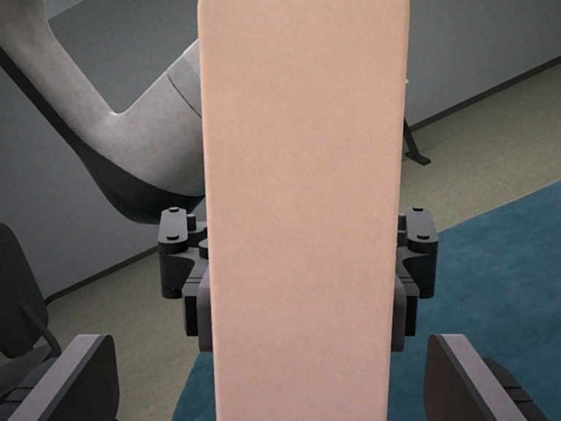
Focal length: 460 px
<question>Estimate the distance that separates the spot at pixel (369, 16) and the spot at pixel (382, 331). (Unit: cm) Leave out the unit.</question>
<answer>8.2</answer>
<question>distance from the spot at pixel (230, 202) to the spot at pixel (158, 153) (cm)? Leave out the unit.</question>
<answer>25.0</answer>
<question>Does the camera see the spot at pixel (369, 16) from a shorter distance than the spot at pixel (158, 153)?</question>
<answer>Yes.</answer>
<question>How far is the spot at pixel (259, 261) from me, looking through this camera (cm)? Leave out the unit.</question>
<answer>12.3</answer>
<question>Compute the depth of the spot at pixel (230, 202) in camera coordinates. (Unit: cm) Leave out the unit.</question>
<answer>11.9</answer>
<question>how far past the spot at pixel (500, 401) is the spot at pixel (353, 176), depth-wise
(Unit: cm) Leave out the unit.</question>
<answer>3.5</answer>
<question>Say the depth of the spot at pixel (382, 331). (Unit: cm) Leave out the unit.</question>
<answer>12.7</answer>
